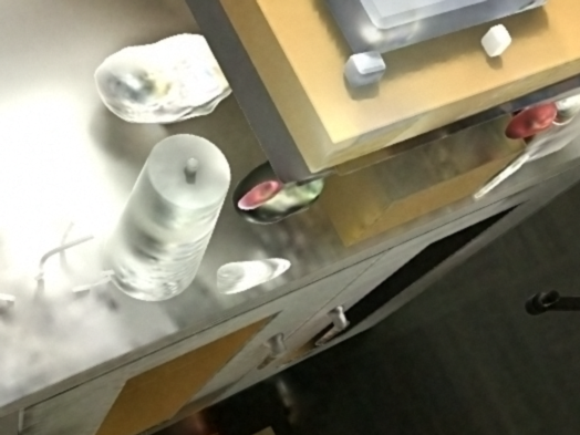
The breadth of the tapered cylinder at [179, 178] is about 2.9 inches.
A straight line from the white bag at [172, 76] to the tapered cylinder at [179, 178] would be 7.9 inches long.
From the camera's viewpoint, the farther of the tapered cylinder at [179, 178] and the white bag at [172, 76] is the white bag.
